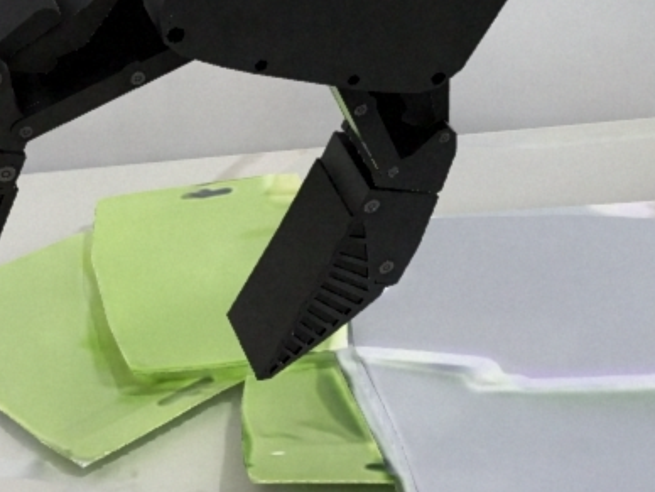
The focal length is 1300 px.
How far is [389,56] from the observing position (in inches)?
11.55

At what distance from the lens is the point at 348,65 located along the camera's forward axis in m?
0.290

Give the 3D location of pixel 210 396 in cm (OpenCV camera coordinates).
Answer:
(-4.8, 6.2, 53.4)

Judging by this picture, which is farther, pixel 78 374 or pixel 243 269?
pixel 243 269

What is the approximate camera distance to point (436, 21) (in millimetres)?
291

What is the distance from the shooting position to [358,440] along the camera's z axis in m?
0.494

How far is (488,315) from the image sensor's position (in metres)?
0.581

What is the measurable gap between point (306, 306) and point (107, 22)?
116 mm

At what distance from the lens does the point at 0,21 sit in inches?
10.83

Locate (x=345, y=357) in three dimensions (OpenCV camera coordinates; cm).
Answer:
(0.7, 4.7, 54.8)

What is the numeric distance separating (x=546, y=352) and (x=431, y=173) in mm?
223

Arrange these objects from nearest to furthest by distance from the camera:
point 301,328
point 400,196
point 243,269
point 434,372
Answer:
point 400,196
point 301,328
point 434,372
point 243,269

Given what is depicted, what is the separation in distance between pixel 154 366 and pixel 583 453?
17.5cm

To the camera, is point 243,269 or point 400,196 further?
point 243,269

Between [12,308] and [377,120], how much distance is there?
31.1 cm

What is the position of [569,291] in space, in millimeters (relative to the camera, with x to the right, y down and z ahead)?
(113, 21, 605)

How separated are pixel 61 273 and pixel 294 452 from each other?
0.189m

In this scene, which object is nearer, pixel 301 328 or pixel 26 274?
pixel 301 328

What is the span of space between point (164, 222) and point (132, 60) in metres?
0.353

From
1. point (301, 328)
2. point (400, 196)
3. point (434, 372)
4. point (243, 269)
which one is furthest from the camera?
point (243, 269)

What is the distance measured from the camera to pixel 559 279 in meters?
0.615

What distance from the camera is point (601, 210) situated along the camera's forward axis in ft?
2.269

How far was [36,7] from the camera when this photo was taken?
0.271m
